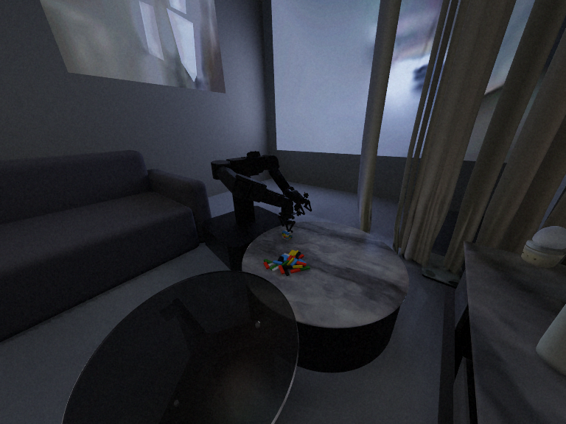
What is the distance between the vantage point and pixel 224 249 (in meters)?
1.383

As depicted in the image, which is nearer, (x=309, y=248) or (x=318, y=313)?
(x=318, y=313)

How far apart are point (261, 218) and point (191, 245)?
65.4 centimetres

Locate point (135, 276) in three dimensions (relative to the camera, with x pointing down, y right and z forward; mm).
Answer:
(476, -1086, 1407)

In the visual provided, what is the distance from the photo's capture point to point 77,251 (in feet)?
3.688

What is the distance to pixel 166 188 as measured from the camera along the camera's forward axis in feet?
6.012

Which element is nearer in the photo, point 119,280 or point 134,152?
point 119,280

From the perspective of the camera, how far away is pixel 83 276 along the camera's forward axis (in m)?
1.173

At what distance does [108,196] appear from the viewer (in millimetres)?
1831

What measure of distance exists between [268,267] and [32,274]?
1254 millimetres

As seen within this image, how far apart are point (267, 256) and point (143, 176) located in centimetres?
176.1

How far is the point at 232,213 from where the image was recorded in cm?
184.1

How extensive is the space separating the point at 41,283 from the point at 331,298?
154.8 centimetres

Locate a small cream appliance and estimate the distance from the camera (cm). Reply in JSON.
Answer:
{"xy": [535, 252], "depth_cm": 90.1}

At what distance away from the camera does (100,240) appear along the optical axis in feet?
3.933

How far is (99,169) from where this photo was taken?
1.739 meters

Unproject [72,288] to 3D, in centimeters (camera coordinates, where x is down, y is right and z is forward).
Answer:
(45.9, -126.6, 114.6)

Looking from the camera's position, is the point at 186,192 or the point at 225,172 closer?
the point at 225,172
